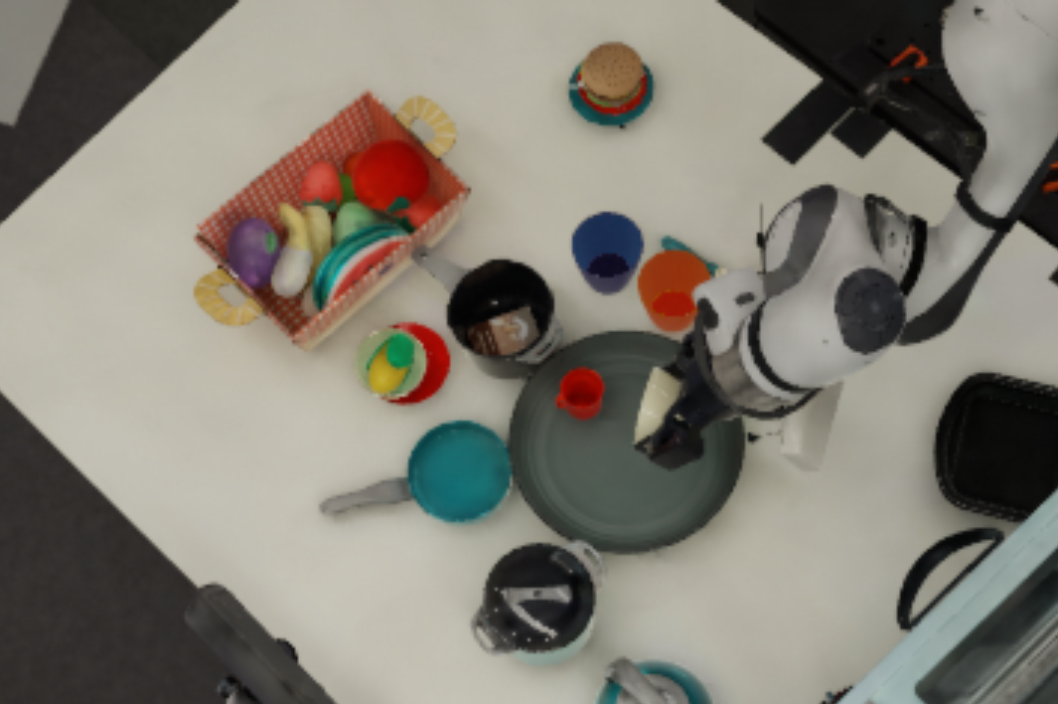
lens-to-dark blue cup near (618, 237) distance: 1.84 meters.
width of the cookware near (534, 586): 0.11 meters.
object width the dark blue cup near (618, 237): 0.08 meters.
